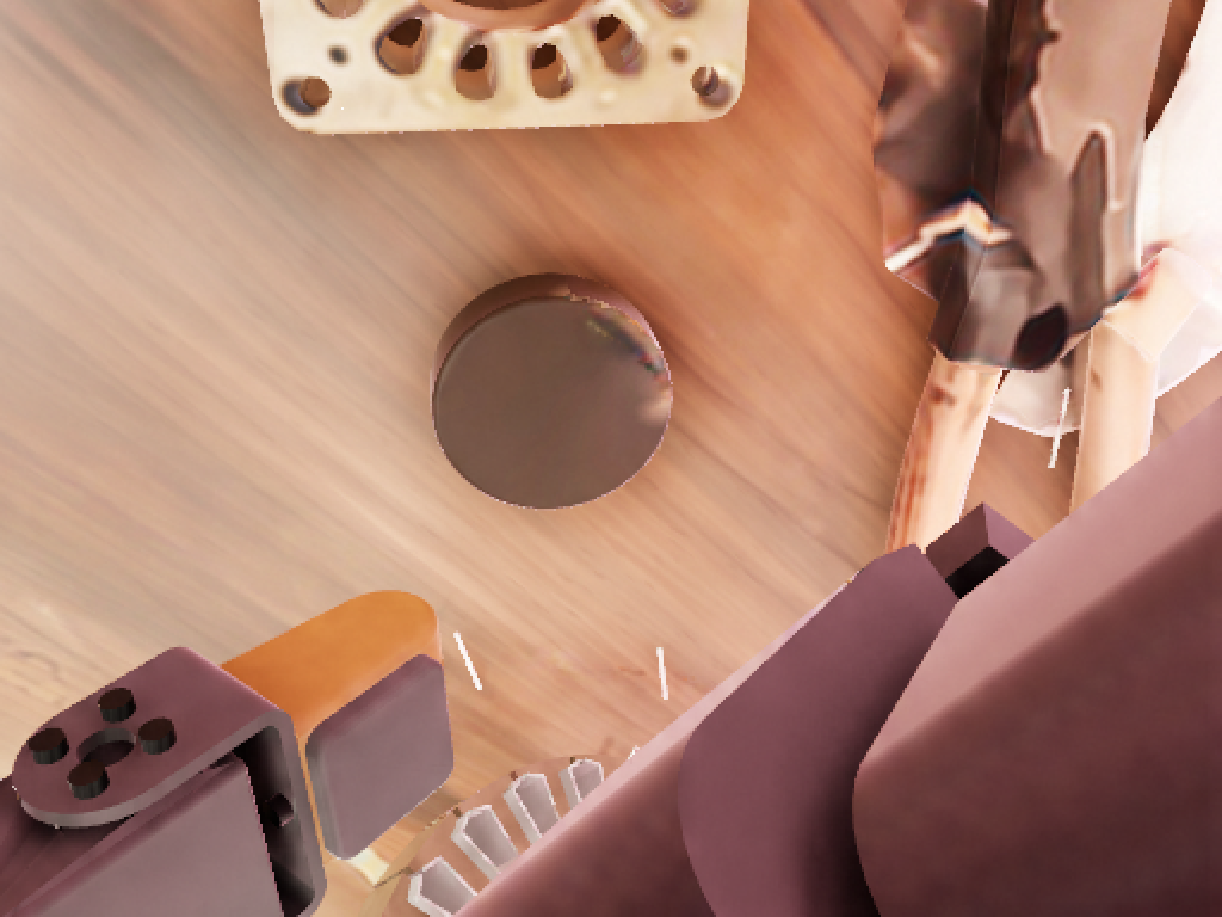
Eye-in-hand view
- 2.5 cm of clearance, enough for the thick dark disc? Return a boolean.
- False
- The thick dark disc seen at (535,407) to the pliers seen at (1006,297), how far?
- 10 cm
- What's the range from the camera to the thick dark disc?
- 22 cm
